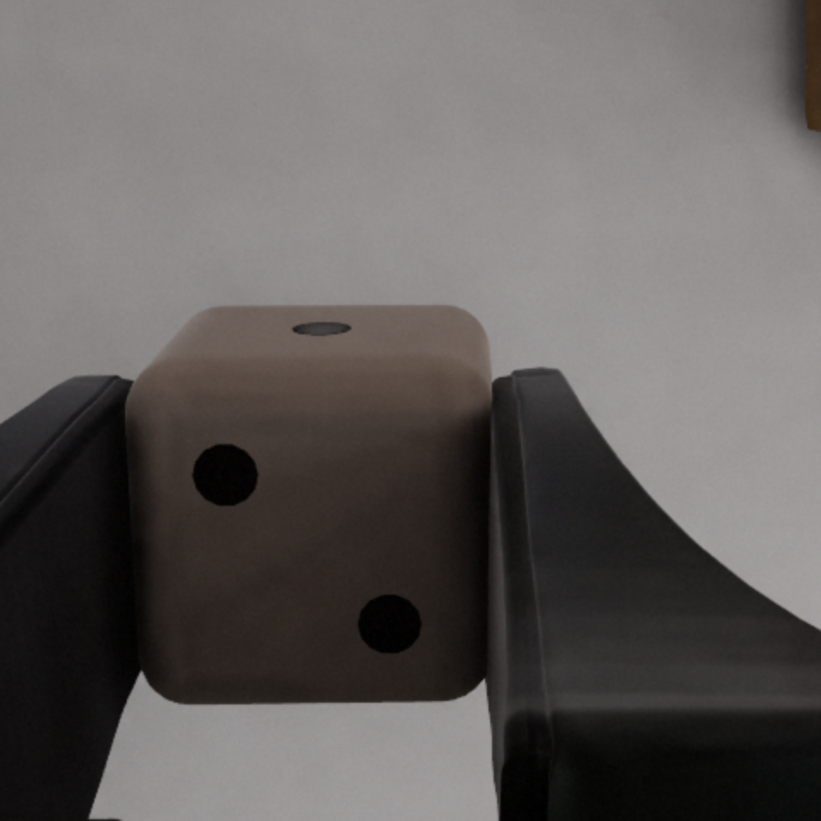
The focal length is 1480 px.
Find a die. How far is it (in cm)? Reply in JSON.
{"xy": [249, 539], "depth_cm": 11.9}
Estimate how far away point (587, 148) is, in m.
0.256
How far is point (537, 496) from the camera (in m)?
0.100
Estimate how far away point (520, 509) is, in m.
0.098
